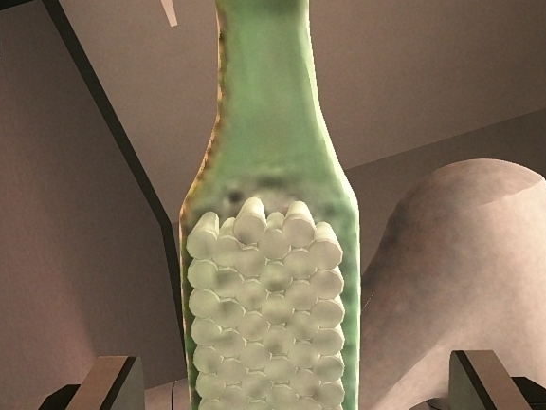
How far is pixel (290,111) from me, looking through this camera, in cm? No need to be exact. Roughly 14 centimeters.
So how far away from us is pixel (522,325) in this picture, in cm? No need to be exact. Depth: 45 centimeters.
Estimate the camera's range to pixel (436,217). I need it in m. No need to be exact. Maybe 0.46 meters.
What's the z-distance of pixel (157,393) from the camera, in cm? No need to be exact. Somewhere near 50 centimeters.
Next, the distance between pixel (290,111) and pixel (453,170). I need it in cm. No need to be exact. My estimate is 35 centimeters.
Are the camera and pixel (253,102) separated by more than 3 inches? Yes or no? Yes.
